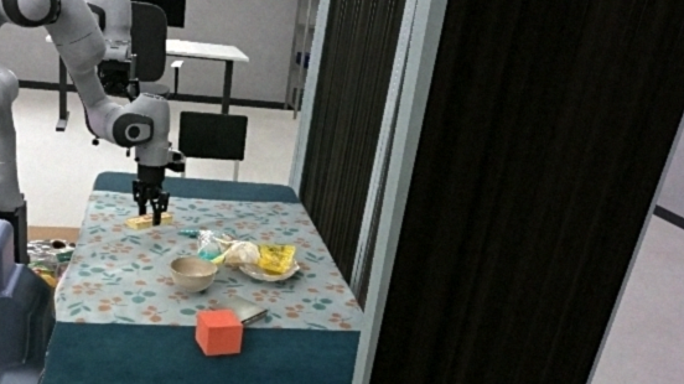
**Question:** Between the beige bowl at <191, 266> and the chair at <229, 131>, what's closest to the camera?
**Answer:** The beige bowl

**Question:** For this image, determine the depth of the salmon-pink cube at <212, 333>. (in m)
**Answer:** 1.36 metres

**Question:** Checking: how far is the yellow snack bag at <280, 258> from my camera right now? (in m)
**Answer:** 1.81 metres

**Question:** What distance is the spot at pixel <517, 250> from the camera at? (in m)
**Answer:** 1.27 metres

